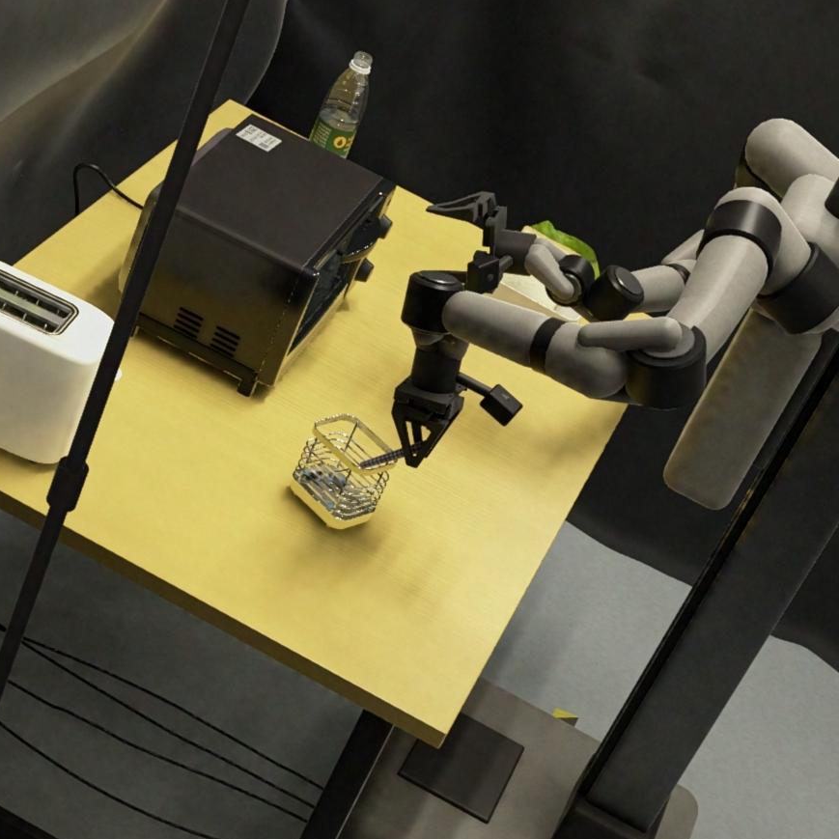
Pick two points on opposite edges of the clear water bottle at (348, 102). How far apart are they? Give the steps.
True size ≈ 6.1 cm
Opposite edges: (327, 94), (364, 109)
Apparent size = √((364 − 327)² + (109 − 94)²) = 40 px
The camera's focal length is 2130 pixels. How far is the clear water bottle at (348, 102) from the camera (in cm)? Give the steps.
Distance from the camera = focal length × true size / apparent size = 2130 × 6.1 / 40 = 324.8 cm
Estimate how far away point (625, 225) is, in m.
3.836
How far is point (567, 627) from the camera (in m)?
3.879
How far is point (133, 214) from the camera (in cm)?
306.1
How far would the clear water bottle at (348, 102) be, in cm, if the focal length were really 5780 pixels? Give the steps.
Distance from the camera = focal length × true size / apparent size = 5780 × 6.1 / 40 = 881.5 cm
